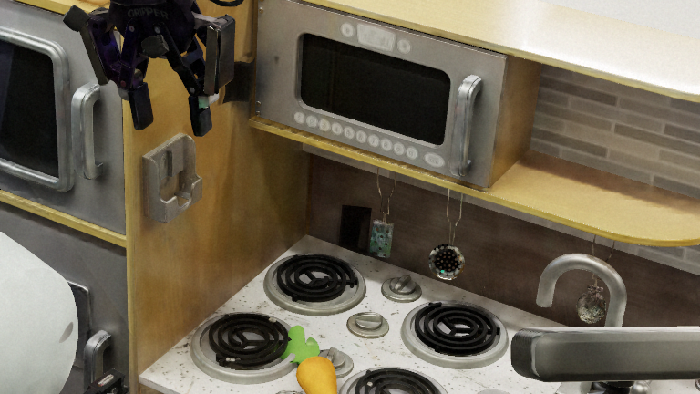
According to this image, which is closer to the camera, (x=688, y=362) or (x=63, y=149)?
(x=688, y=362)

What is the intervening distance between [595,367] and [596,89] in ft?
2.622

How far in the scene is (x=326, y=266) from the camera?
162.6cm

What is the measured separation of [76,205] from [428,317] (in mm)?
465

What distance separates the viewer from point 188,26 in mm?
986

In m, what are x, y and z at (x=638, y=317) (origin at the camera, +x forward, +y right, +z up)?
(1.518, 0.360, -0.151)

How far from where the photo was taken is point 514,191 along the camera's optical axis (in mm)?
1369

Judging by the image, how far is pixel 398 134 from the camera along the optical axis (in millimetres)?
1395

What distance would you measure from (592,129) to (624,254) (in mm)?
178

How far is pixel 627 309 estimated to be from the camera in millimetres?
1521

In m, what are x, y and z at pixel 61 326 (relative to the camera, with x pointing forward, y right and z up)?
(0.589, -0.140, -0.063)

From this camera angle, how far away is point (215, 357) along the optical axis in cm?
145.7

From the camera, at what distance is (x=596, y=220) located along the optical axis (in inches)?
52.11

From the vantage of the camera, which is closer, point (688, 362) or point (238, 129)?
point (688, 362)

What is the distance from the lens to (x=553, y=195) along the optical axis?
1366 mm

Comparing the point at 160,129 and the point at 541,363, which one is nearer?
the point at 541,363

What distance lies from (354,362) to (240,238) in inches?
8.68
